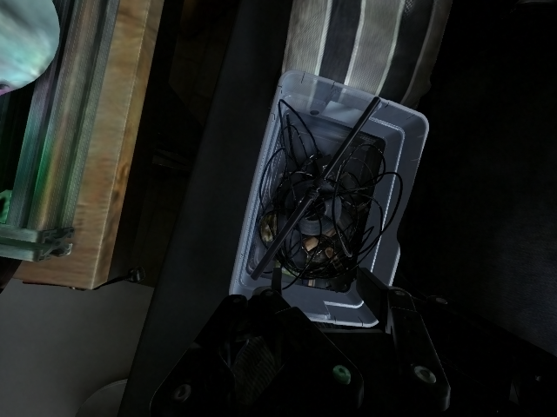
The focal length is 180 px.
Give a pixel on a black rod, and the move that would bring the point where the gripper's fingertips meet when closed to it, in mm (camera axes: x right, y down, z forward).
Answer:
(308, 199), offset (43, -81, 308)

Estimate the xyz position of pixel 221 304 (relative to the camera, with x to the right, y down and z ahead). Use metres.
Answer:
(-0.031, 0.051, 0.098)

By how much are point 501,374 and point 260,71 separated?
0.69 meters

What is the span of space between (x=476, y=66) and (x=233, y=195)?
701mm

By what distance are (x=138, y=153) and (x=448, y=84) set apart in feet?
2.36

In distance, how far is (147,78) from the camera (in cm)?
27.6

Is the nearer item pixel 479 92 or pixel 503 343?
pixel 503 343

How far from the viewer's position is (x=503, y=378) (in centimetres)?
7.7

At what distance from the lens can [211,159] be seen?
53.6 centimetres

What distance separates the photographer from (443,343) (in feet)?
0.32

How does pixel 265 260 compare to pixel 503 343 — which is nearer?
pixel 503 343

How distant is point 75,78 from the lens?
21.4cm

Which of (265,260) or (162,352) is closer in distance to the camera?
(265,260)

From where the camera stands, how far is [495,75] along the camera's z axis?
410mm

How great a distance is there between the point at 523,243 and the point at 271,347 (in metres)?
0.45

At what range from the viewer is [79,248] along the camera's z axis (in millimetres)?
253

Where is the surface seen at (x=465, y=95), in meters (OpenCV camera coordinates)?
(0.439, -0.265, 0.430)

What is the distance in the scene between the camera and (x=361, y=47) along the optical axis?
0.43 meters
